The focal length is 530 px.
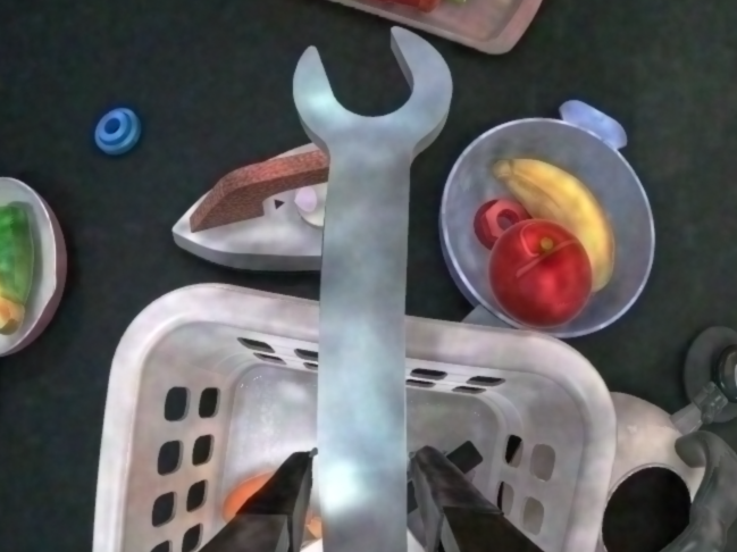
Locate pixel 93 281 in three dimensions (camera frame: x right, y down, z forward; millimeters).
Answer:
(-176, 1, 307)

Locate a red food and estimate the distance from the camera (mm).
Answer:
[549, 269], 243 mm

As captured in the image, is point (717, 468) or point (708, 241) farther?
point (708, 241)

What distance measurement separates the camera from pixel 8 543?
0.27 metres

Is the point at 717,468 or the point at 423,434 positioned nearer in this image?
the point at 717,468

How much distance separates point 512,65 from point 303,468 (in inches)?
12.22

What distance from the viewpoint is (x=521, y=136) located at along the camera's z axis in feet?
0.94

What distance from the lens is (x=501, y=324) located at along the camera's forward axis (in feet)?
0.81

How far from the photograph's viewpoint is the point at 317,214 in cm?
27.8

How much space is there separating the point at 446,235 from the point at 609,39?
231 millimetres

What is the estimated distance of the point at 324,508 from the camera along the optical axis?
0.391 feet

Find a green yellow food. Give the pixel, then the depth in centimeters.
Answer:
[8, 295], 27.7 centimeters

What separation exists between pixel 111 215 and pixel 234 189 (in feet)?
0.42

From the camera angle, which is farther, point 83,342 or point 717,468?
point 83,342

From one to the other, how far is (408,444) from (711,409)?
16.6 cm

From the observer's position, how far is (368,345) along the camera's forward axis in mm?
128

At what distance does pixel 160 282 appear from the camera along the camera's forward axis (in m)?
0.31

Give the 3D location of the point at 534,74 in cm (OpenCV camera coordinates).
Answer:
(11.3, -14.0, 33.4)

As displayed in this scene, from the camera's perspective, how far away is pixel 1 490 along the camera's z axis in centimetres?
27.9
